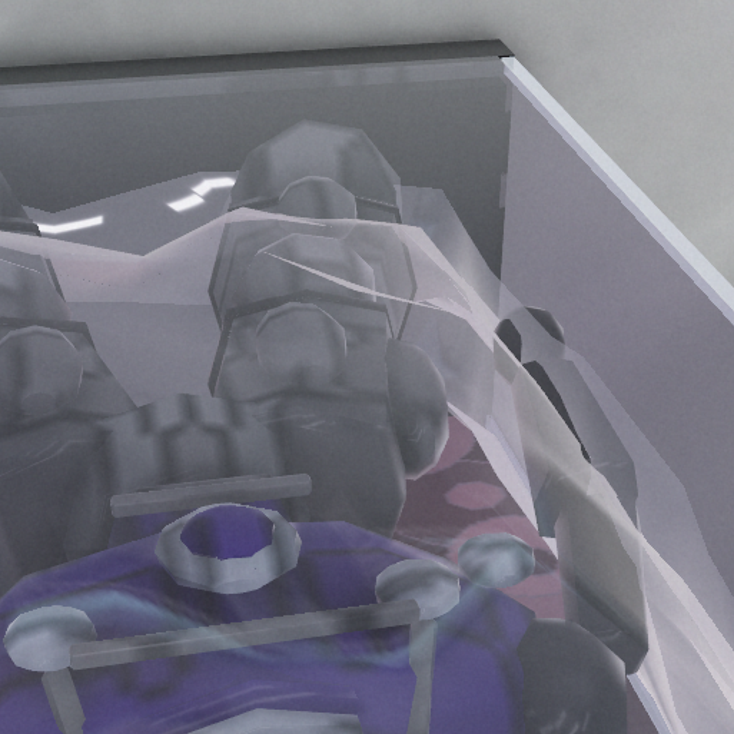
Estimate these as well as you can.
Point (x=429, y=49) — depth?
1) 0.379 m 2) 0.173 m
2) 0.173 m
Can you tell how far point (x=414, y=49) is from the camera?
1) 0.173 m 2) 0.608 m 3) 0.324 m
1) 0.173 m
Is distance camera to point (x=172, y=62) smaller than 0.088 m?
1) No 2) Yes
1) No
